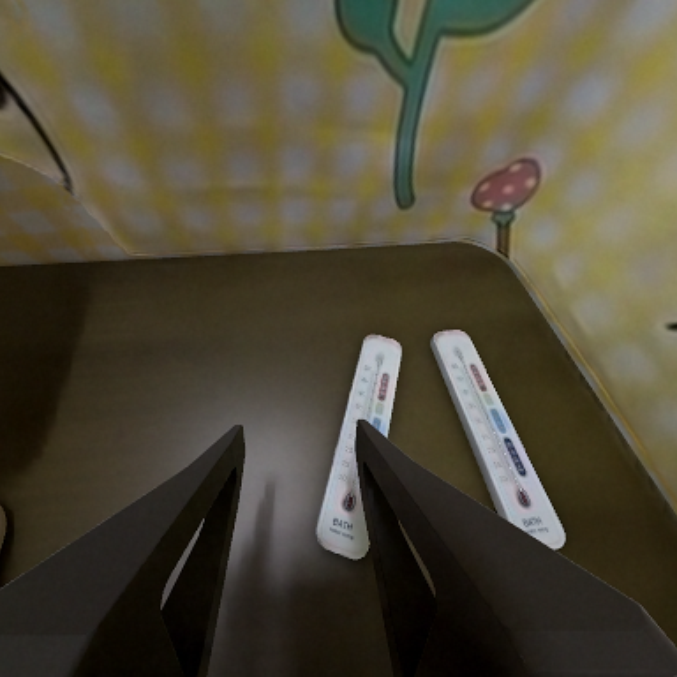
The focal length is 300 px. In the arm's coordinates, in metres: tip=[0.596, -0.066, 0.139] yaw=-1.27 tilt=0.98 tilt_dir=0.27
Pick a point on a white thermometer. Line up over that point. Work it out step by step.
White thermometer: pixel (492, 445)
Spot straight below the gripper: (294, 470)
Gap right in the picture ≈ 0.127 m
Gap up in the picture ≈ 0.013 m
Picture right, in the arm's axes = (cos(yaw), sin(yaw)) = (cos(-1.27), sin(-1.27)) = (0.296, -0.955)
Picture up, in the arm's axes = (-sin(yaw), cos(yaw)) = (0.955, 0.296)
Move = gap right × picture right + gap up × picture up = 0.127 × (0.296, -0.955) + 0.013 × (0.955, 0.296) = (0.050, -0.117) m
Goal = tip + move = (0.596, -0.066) + (0.050, -0.117) = (0.646, -0.183) m
Distance to move = √(0.050² + (-0.117)²) = 0.127 m
Lined up before the move (within 0.02 m)? 0.127 ≥ 0.02, so no
